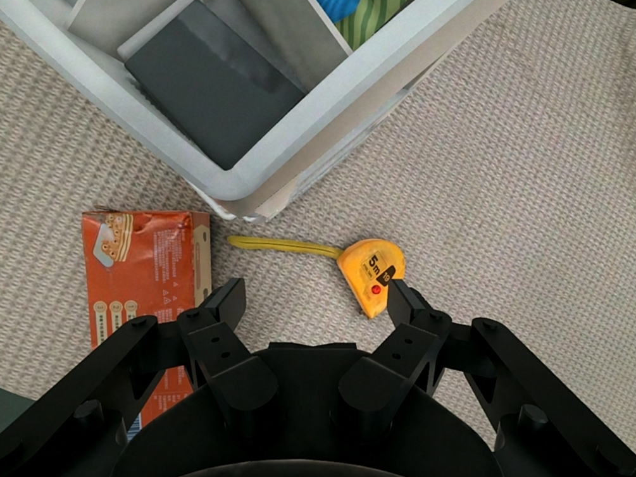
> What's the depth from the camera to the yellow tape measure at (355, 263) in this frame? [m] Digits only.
0.260
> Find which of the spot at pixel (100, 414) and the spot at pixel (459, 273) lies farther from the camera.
spot at pixel (459, 273)
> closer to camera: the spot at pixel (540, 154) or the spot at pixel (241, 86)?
spot at pixel (241, 86)
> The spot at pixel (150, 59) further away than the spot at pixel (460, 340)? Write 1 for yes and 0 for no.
0
